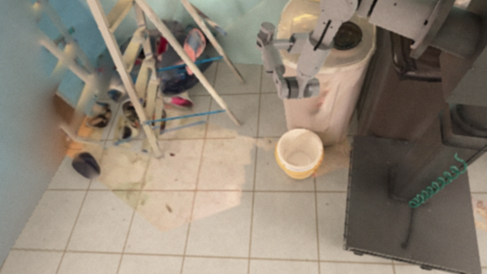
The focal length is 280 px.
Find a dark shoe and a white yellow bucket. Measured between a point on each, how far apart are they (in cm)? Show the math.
Dark shoe: at (90, 170), depth ≈ 212.5 cm
White yellow bucket: at (291, 146), depth ≈ 197.6 cm
Offset across the image ≈ 152.7 cm
Depth offset = 212.5 - 197.6 = 14.9 cm
Straight-line distance = sqrt(offset across the image^2 + depth offset^2) = sqrt(152.7^2 + 14.9^2) = 153.4 cm
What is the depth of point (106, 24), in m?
1.307
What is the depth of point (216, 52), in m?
2.512
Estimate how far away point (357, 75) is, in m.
1.395
